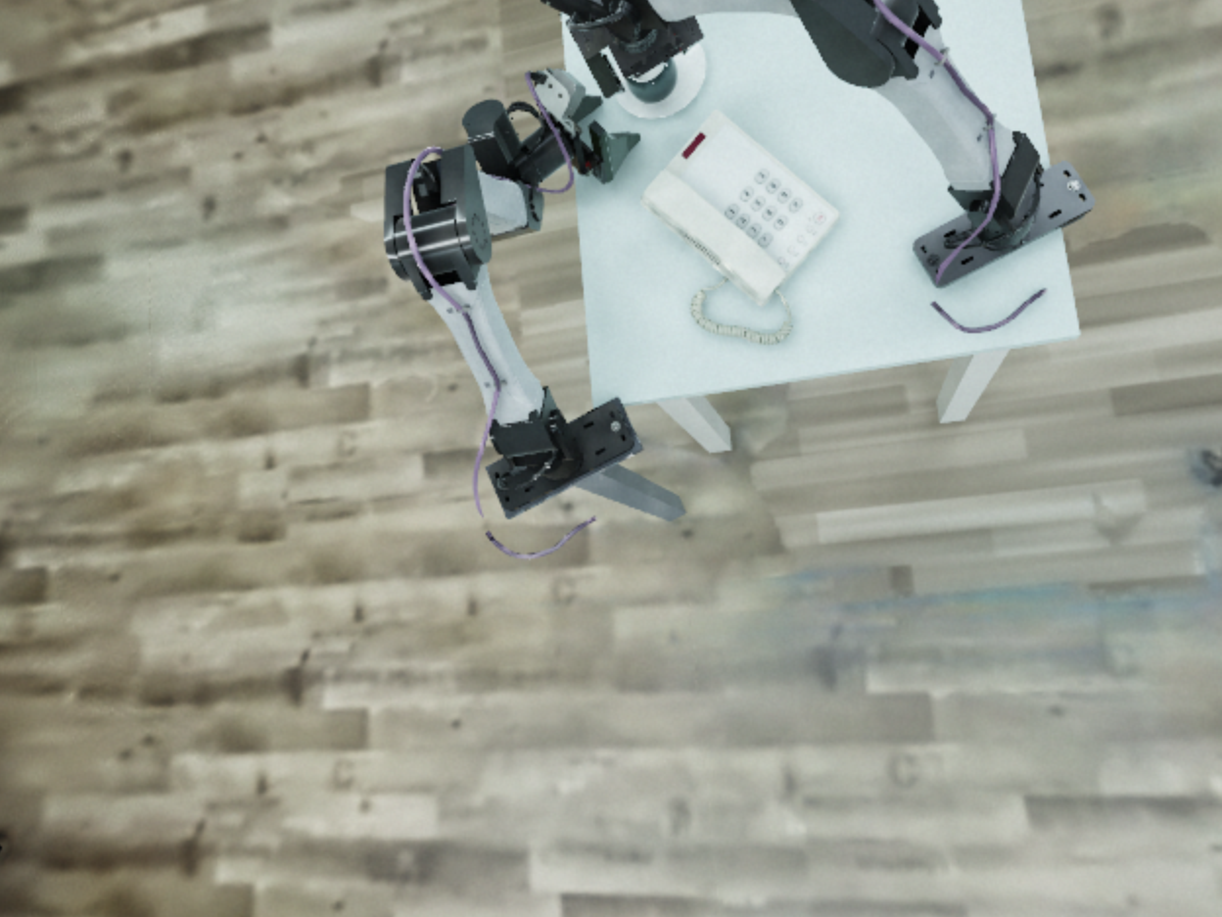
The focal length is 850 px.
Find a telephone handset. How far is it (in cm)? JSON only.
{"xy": [668, 198], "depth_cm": 107.8}
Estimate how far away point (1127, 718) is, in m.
1.59
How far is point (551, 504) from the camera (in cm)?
195.7
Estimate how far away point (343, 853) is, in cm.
198.2
